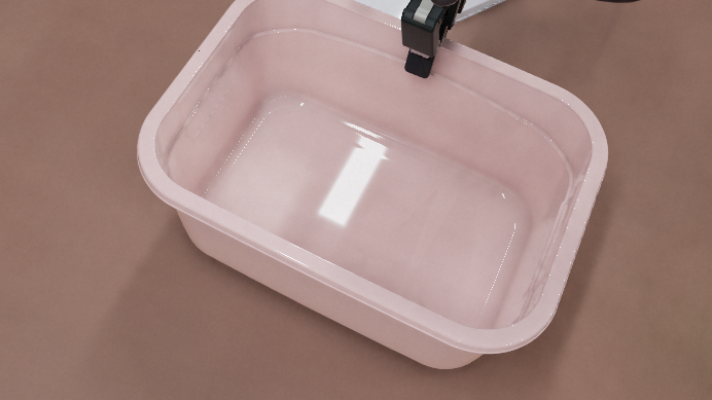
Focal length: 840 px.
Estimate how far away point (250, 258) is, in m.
0.664
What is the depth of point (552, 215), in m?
0.690
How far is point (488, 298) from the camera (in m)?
0.725
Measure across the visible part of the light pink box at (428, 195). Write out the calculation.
Real size ~ 33.0 cm
Opposite edges: (177, 75), (572, 264)
Apparent size = sqrt((572 - 177)**2 + (264 - 75)**2) = 438 px
